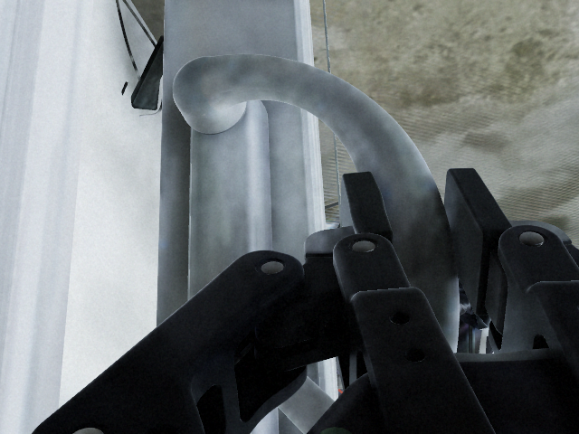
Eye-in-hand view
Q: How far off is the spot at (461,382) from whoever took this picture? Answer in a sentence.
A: From the viewpoint of this photo, the spot at (461,382) is 8 cm away.
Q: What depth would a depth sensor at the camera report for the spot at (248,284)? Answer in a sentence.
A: Seen from the camera, the spot at (248,284) lies at a depth of 12 cm.
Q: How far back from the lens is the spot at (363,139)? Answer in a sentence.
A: The z-distance from the camera to the spot at (363,139) is 18 cm.
